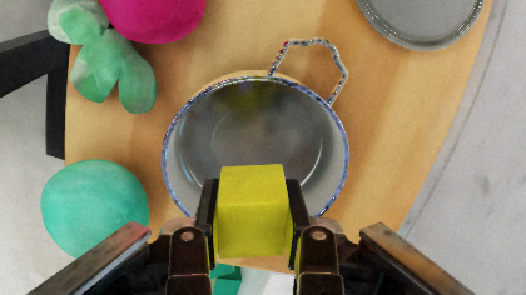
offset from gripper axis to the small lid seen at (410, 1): right by 91 mm, up by 89 mm
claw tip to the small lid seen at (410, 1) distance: 137 mm
